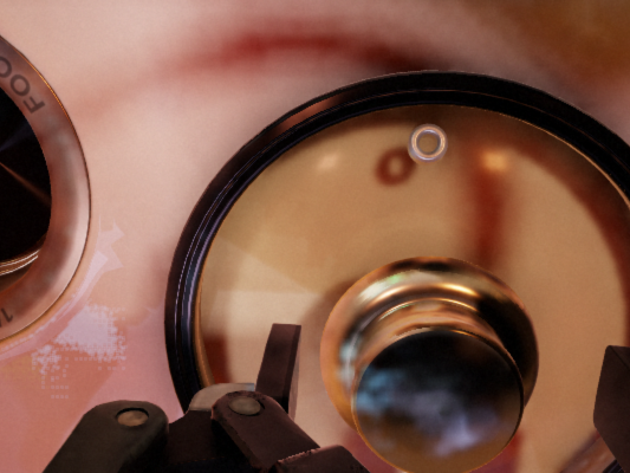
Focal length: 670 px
[request] What's the camera depth reading for the spot at pixel (455, 85), in cm? Answer in JSON.
[reply] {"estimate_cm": 17}
[request] So how far away from us is the spot at pixel (47, 146) in this picture, in cm? Answer in JSON.
[reply] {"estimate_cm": 21}
[request] The spot at pixel (448, 395) — depth, in cm? Answer in JSON.
[reply] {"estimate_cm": 16}
[request] What's the depth of the spot at pixel (455, 466) in this frame, in cm? Answer in JSON.
[reply] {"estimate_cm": 17}
[request] What's the distance from my viewpoint to the spot at pixel (71, 263), in cm? Answer in JSON.
[reply] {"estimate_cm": 22}
[request] Report the depth value at the spot at pixel (216, 388). (Unit: cm) Answer in JSON.
[reply] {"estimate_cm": 13}
[request] How far away does the spot at pixel (17, 116) sit from the point where this was shot, in cm? Answer in JSON.
[reply] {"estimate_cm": 25}
